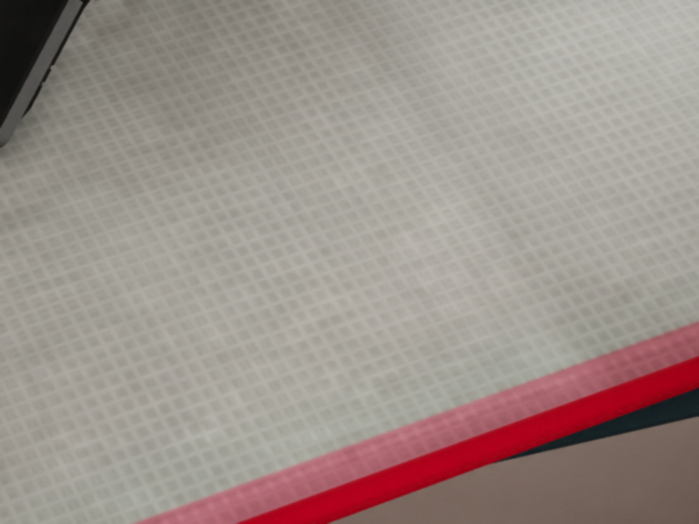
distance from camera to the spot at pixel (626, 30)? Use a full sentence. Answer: From the lens, the spot at pixel (626, 30) is about 24 inches away.
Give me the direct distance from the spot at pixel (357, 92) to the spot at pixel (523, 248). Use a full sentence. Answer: distance from the spot at pixel (357, 92) to the spot at pixel (523, 248) is roughly 2 inches
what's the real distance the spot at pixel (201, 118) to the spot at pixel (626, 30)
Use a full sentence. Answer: A straight line from the spot at pixel (201, 118) to the spot at pixel (626, 30) would be 4 inches long.
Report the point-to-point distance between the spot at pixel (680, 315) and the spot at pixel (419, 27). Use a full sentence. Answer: Measured in 3D, the distance from the spot at pixel (680, 315) to the spot at pixel (419, 27) is 4 inches.
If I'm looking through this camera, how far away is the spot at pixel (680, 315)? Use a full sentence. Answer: The z-distance from the camera to the spot at pixel (680, 315) is 22 inches.
